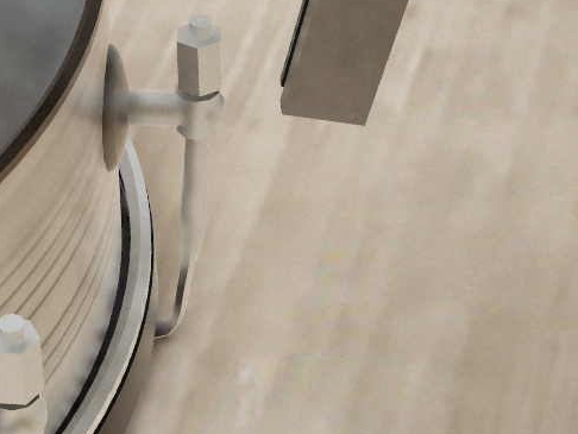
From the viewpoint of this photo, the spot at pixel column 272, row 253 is 50cm away.
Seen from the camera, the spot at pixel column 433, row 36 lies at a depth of 57cm.
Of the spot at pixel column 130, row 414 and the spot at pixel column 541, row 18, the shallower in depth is the spot at pixel column 130, row 414.
